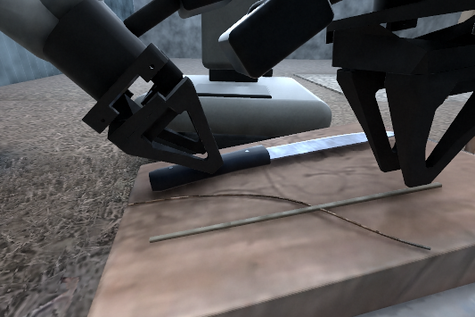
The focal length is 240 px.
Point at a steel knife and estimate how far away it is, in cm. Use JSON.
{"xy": [240, 162], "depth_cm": 21.9}
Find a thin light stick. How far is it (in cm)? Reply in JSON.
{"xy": [245, 221], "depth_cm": 15.7}
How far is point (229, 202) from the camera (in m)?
0.184
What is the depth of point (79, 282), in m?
0.347
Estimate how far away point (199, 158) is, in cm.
19.5
